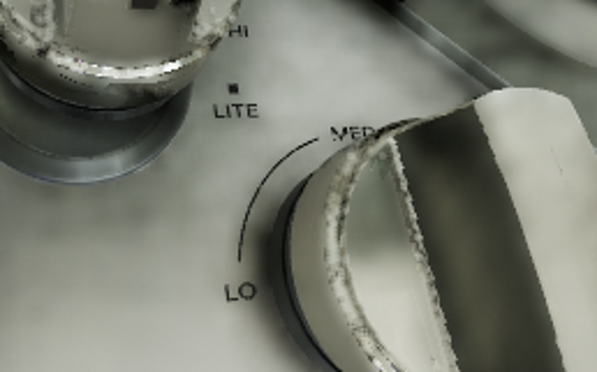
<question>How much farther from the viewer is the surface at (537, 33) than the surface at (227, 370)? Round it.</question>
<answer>10 centimeters</answer>
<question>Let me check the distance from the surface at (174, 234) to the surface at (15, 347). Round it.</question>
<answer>3 centimeters</answer>
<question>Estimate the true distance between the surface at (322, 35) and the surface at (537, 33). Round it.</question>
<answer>11 centimeters</answer>
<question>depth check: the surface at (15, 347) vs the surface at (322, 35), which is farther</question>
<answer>the surface at (322, 35)</answer>
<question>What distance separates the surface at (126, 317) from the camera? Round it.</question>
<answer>8 centimeters</answer>
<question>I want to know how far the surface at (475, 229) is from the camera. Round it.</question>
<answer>7 centimeters</answer>
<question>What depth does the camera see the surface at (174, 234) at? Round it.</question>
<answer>9 centimeters</answer>
